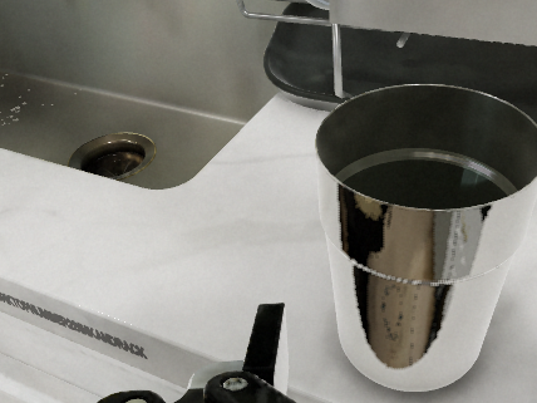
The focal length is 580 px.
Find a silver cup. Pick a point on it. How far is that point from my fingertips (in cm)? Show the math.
Where the fingertips would meet: pixel (431, 312), depth ~ 17.3 cm
Silver cup: pixel (412, 212), depth ~ 15.5 cm
Ahead = object depth - fingertip depth = 15.5 - 17.3 = -1.8 cm
Right of the fingertips ~ -0.9 cm
Down from the fingertips ~ -2.9 cm
Straight-line distance = sqrt(ahead**2 + right**2 + down**2) = sqrt((-1.8)**2 + (-0.9)**2 + (-2.9)**2) = 3.5 cm
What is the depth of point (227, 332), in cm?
25.2
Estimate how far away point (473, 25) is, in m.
0.291
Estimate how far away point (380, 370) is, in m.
0.215
